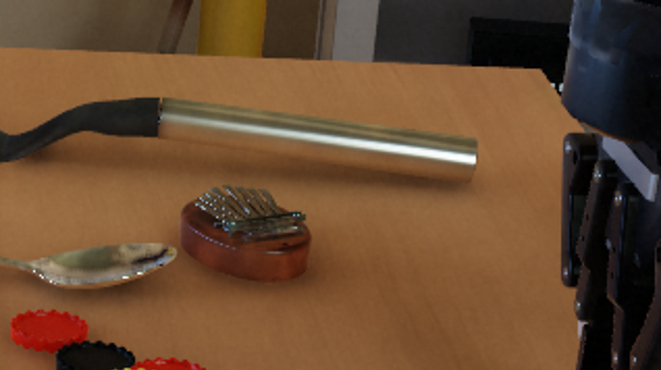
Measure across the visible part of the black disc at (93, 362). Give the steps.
Physical size ≈ 3.2 cm
Edges: (56, 362), (135, 362)
Size in the image = 135 - 56 = 79 px
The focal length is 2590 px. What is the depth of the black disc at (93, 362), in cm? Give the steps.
Depth = focal length * physical size / size in the image = 2590 * 3.2 / 79 = 104.9 cm
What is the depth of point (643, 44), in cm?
87.4
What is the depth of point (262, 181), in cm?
126.7
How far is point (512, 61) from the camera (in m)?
2.780
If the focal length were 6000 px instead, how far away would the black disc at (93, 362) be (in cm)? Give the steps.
Depth = focal length * physical size / size in the image = 6000 * 3.2 / 79 = 243.0 cm
